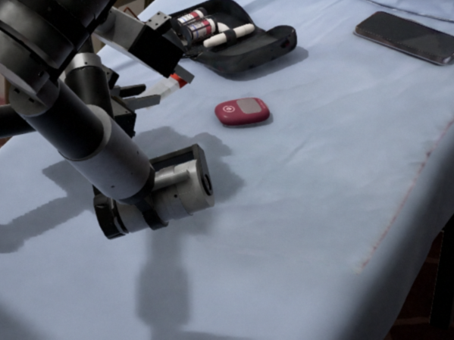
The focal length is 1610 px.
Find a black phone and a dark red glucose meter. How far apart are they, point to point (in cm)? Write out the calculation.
Black phone: pixel (427, 45), depth ≈ 259.5 cm
Dark red glucose meter: pixel (230, 110), depth ≈ 237.6 cm
Difference across the image ≈ 33.2 cm
Depth difference = 259.5 - 237.6 = 21.9 cm
Distance = sqrt(difference across the image^2 + depth difference^2) = sqrt(33.2^2 + 21.9^2) = 39.8 cm
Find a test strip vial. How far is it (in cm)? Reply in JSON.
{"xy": [205, 28], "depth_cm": 256.0}
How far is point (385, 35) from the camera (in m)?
2.61
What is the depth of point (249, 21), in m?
2.62
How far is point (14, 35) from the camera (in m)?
1.56
